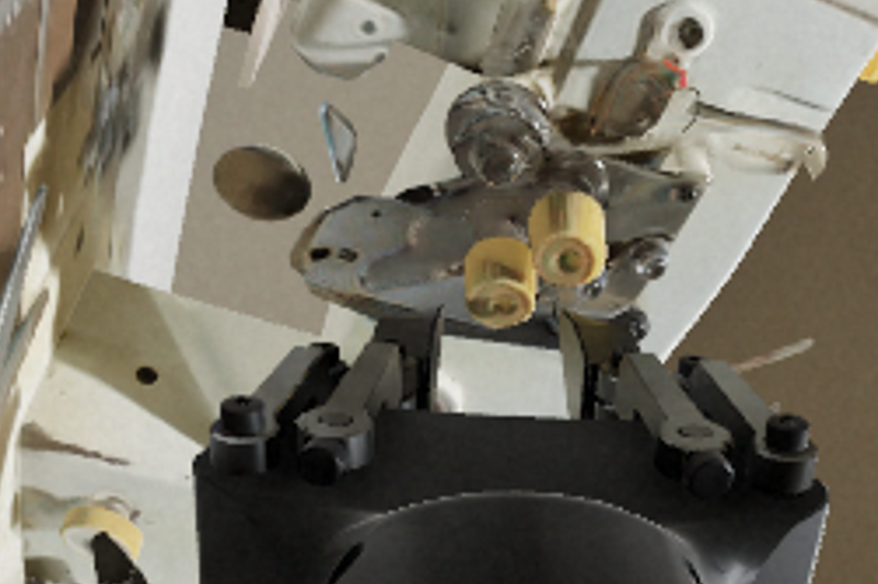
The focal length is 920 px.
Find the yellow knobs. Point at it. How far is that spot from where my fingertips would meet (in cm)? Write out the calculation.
Where the fingertips would meet: at (501, 319), depth ≈ 23.9 cm
Yellow knobs: at (550, 232), depth ≈ 23.5 cm
Forward = object depth − fingertip depth = 23.5 − 23.9 = -0.4 cm
Right of the fingertips ≈ 1.2 cm
Down from the fingertips ≈ -2.3 cm
Straight-line distance = √(forward² + right² + down²) = √((-0.4)² + 1.2² + (-2.3)²) = 2.6 cm
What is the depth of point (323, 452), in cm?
12.0
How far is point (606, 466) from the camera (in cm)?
12.9
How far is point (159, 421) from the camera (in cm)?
38.8
